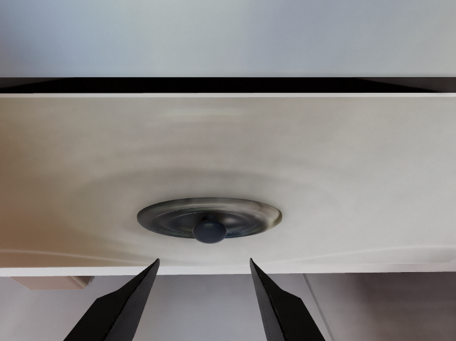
To grasp the spot at pixel (81, 295), the jaws have to slide left.
To grasp the spot at pixel (31, 218), the jaws have to slide left.
To grasp the spot at pixel (165, 284), the jaws have to slide left.
The gripper's remaining advance to be level with the spot at pixel (31, 218) is 4.2 centimeters.
The forward offset of the spot at pixel (81, 295) from the gripper's fingertips along the tool axis is 13.5 centimeters.
